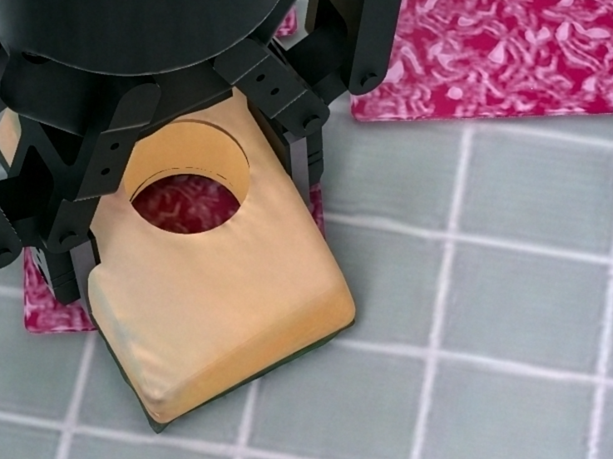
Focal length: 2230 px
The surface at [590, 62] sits 66.5 centimeters from the camera.
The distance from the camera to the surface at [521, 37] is 66.9 centimeters.
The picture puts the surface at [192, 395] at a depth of 59.4 centimeters.
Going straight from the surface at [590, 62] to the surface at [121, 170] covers 17.2 centimeters.
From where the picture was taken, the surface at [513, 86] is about 66.1 centimeters away.
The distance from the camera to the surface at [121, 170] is 55.9 centimeters.
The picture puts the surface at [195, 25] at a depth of 49.4 centimeters.
